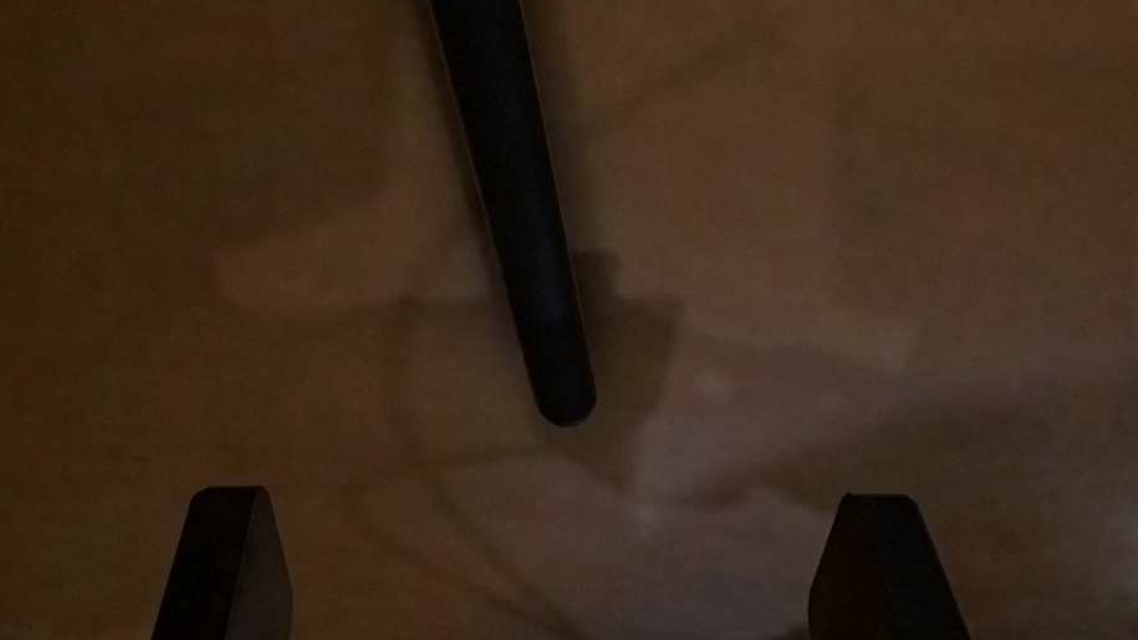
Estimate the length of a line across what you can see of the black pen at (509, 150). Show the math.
True span ≈ 1.1 cm
Edges: (469, 159), (549, 143)
Span in pixels = √((549 − 469)² + (159 − 143)²) = 82 px
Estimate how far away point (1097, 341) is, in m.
0.166
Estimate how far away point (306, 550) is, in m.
0.234
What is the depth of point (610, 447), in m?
0.200
